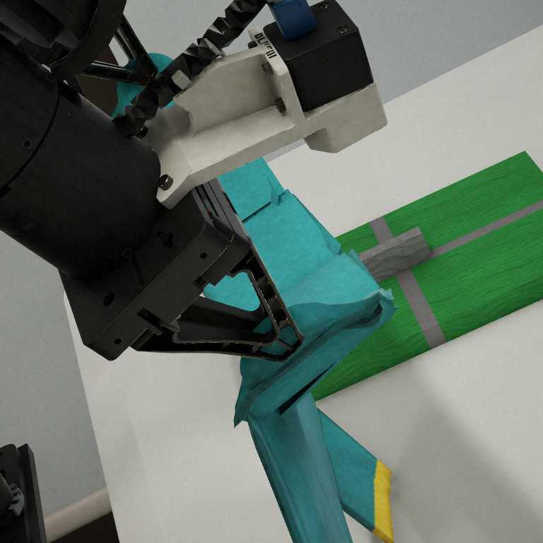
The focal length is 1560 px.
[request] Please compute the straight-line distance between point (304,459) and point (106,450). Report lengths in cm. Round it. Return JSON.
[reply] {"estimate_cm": 59}
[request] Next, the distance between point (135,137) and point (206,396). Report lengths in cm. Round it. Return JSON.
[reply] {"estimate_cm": 76}
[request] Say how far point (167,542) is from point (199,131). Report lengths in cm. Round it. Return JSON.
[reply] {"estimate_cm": 64}
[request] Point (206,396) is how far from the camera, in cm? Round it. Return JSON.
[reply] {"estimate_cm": 132}
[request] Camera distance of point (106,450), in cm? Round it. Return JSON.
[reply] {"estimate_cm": 134}
